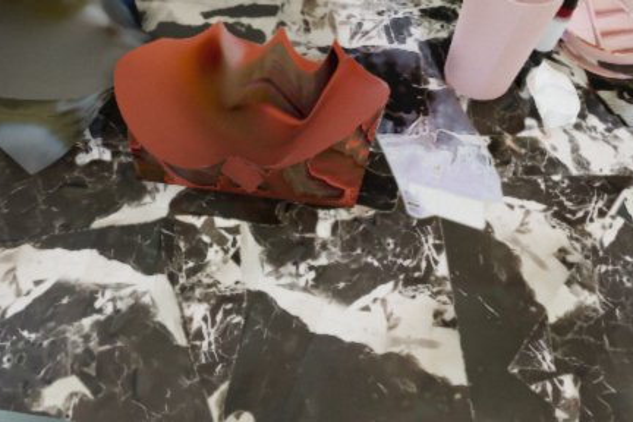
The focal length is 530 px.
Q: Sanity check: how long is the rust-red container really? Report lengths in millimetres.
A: End to end, the rust-red container spans about 219 mm.
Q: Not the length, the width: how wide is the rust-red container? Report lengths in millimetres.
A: The width across the rust-red container works out to 144 mm.
